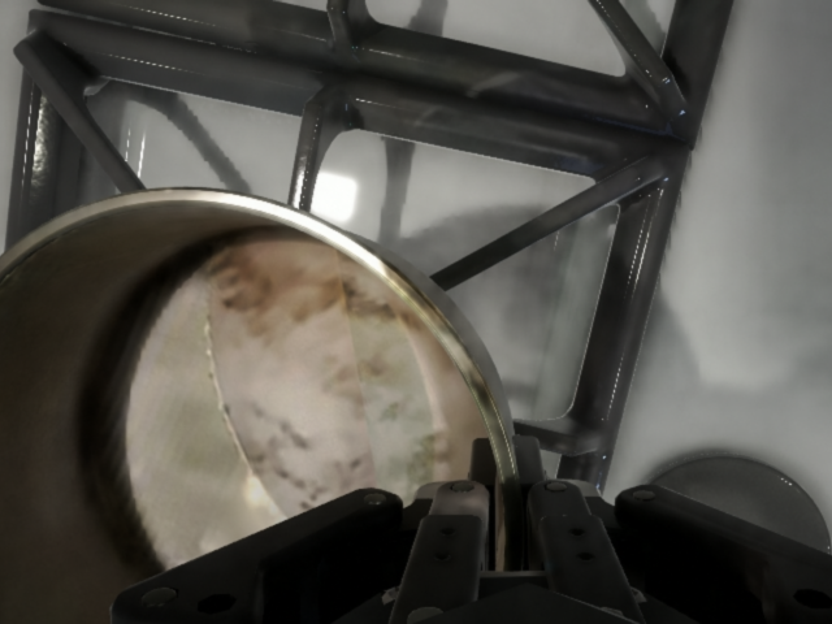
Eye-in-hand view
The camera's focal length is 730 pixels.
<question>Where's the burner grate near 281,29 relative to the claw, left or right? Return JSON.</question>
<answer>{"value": "left"}</answer>
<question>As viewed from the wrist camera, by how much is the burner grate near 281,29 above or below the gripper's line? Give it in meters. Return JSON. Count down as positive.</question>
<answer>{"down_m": -0.139}</answer>
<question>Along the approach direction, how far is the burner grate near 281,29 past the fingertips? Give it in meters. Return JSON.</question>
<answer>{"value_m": 0.091}</answer>
